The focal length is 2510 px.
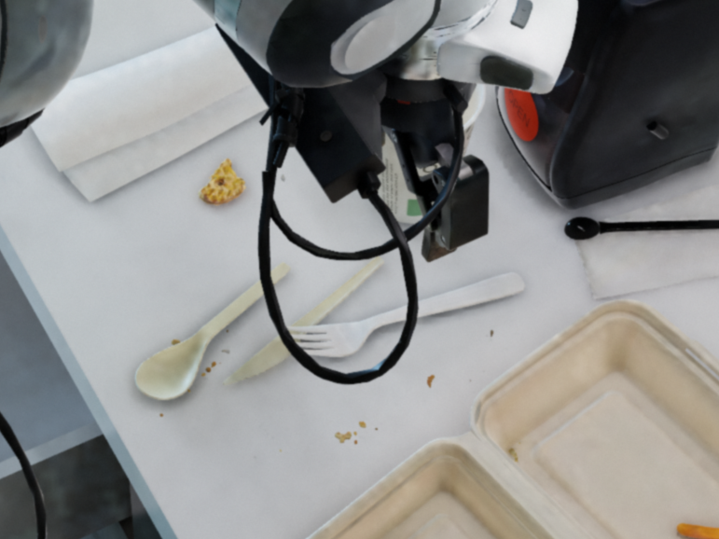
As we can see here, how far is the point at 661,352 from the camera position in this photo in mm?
1680

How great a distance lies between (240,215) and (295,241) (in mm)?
394

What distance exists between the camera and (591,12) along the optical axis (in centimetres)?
163.6

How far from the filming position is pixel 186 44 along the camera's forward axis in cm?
184.3

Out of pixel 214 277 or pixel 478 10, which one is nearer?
pixel 478 10

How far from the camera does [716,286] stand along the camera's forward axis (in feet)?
5.752

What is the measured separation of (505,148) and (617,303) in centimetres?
18.4

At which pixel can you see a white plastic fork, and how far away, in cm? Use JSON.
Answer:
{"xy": [342, 337], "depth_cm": 171.5}

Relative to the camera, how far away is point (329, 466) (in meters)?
1.660

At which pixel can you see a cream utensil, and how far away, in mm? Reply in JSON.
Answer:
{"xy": [344, 288], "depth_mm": 1738}

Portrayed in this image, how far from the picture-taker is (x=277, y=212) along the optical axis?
1383 mm

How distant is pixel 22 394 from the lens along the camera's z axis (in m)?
1.911

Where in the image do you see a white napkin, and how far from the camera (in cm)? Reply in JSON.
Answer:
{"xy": [626, 269], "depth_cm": 175.7}

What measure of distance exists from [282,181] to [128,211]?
0.112 metres

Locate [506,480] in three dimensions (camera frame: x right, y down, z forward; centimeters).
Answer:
(9.4, 13.5, 160.7)

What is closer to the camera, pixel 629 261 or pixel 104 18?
pixel 629 261

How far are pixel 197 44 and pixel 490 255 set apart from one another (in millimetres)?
273

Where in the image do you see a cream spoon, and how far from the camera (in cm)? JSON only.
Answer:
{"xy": [172, 381], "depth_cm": 169.1}

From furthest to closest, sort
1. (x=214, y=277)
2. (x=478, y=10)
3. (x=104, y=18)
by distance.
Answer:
(x=104, y=18)
(x=214, y=277)
(x=478, y=10)

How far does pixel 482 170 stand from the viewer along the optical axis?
1.461 meters

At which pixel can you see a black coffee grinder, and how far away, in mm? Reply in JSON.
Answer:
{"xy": [667, 76], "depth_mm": 1678}

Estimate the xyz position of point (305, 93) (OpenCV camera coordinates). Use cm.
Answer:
(-3.0, -9.8, 140.4)
